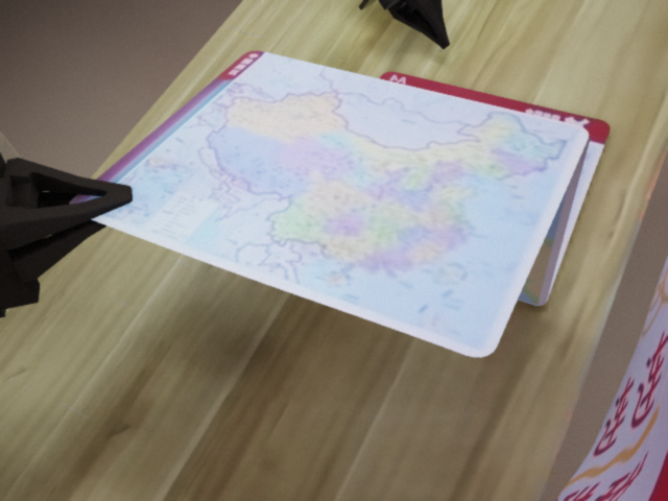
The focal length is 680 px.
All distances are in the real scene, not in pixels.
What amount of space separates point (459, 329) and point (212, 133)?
237 mm

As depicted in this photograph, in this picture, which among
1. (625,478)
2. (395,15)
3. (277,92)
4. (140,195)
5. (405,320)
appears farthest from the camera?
(395,15)

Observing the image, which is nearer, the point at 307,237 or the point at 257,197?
the point at 307,237

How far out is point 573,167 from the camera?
44.1 centimetres

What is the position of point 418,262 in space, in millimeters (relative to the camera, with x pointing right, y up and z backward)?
(48, -7, -387)

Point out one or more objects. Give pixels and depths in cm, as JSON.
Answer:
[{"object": "folded map", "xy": [472, 223], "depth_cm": 40.7}]

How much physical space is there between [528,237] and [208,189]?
20.2 centimetres

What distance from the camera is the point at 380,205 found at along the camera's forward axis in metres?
0.423

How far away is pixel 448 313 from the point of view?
14.16 inches

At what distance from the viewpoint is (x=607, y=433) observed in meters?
0.531

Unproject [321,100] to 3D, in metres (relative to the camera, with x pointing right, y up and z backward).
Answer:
(-0.009, 0.112, -0.508)

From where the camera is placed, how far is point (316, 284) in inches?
14.88

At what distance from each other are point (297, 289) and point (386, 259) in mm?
55

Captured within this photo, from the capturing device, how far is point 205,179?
17.63 inches

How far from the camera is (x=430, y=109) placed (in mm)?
495

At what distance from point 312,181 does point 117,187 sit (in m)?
0.126

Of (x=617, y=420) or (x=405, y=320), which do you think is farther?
(x=617, y=420)

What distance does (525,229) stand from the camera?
15.85 inches
